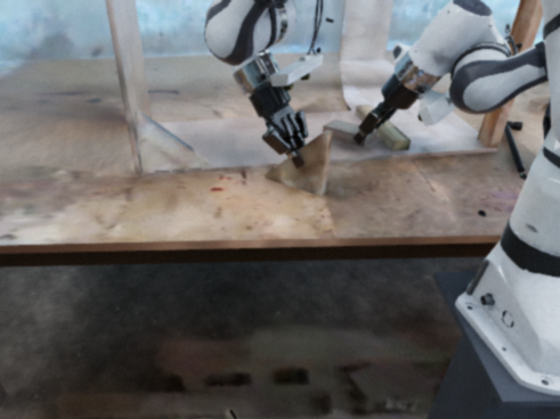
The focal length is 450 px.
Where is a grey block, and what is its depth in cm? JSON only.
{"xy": [348, 130], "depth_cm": 108.9}
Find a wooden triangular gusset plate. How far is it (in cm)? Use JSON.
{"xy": [314, 173], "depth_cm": 93.3}
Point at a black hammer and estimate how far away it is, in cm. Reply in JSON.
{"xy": [514, 149], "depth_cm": 106.4}
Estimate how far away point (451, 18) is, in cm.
81.6
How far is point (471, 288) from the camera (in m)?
0.67
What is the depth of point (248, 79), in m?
0.87
